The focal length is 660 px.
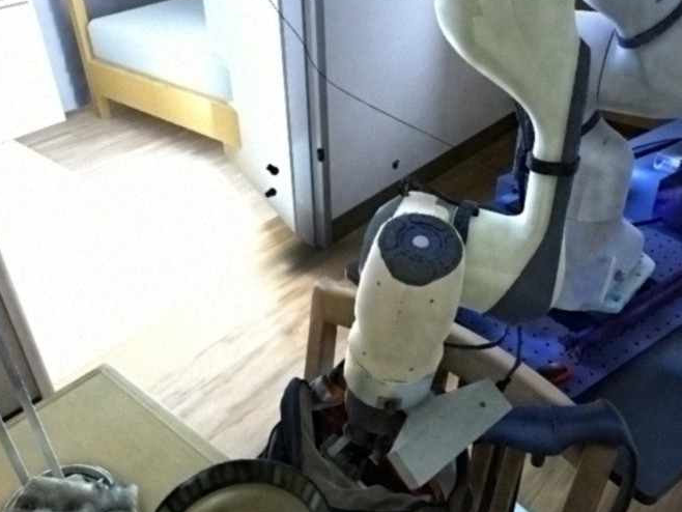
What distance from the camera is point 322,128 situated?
232.1 cm

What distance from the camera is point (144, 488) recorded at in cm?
79.1

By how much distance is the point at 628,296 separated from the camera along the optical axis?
95.7 cm

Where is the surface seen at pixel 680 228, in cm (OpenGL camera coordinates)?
(61.2, 4.9, -119.4)

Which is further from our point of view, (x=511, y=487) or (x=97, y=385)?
(x=97, y=385)

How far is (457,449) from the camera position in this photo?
0.601 m

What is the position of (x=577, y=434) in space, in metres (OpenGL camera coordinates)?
(0.256, -0.194, -0.709)

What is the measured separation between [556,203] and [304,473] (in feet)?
1.375

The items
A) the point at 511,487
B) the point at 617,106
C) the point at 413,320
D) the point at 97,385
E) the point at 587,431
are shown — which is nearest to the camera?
the point at 413,320

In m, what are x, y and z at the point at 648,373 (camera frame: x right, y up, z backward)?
(0.427, -0.164, -0.915)

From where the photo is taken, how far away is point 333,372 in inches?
35.81

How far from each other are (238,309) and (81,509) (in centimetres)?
160.8

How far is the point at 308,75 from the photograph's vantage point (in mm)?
2240

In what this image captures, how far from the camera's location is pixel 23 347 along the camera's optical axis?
5.664ft

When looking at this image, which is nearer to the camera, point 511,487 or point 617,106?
point 617,106

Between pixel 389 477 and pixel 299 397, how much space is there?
0.175m

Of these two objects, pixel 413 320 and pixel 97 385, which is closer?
pixel 413 320

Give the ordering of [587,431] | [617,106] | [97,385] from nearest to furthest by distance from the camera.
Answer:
1. [587,431]
2. [617,106]
3. [97,385]

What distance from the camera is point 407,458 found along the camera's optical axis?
0.580 m

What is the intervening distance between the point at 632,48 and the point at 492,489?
77.0cm

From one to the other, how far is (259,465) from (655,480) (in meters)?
0.464

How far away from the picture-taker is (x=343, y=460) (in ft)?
2.193

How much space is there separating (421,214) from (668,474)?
48.9 cm
